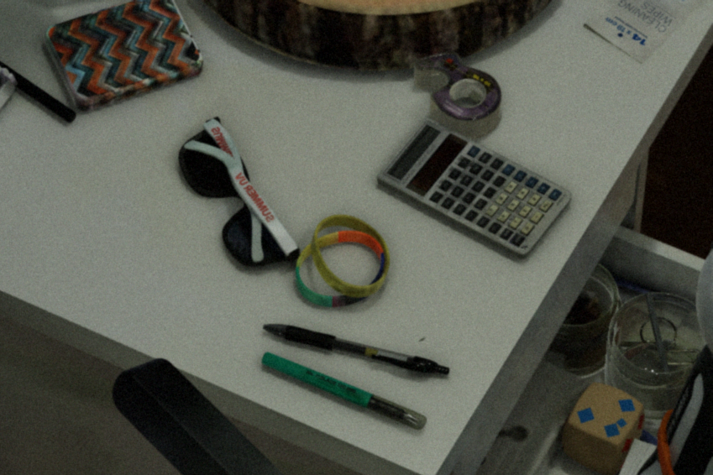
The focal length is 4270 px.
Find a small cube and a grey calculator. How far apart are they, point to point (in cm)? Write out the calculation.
Small cube: at (595, 427), depth ~ 336.6 cm
Grey calculator: at (459, 196), depth ~ 323.9 cm
Gap across the image ~ 21.0 cm
Depth gap = 336.6 - 323.9 = 12.7 cm
Total distance = sqrt(gap across the image**2 + depth gap**2) = sqrt(21.0**2 + 12.7**2) = 24.5 cm
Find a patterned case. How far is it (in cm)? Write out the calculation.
Location: (105, 54)
Opposite edges: (58, 71), (188, 29)
Apparent span = sqrt((188 - 58)**2 + (71 - 29)**2) = 137 px
Real span ~ 10.8 cm
Depth = focal length * real span / apparent span = 4270 * 10.8 / 137 = 336.6 cm
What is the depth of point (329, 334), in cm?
318.4
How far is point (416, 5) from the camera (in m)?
3.27
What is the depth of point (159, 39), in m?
3.33
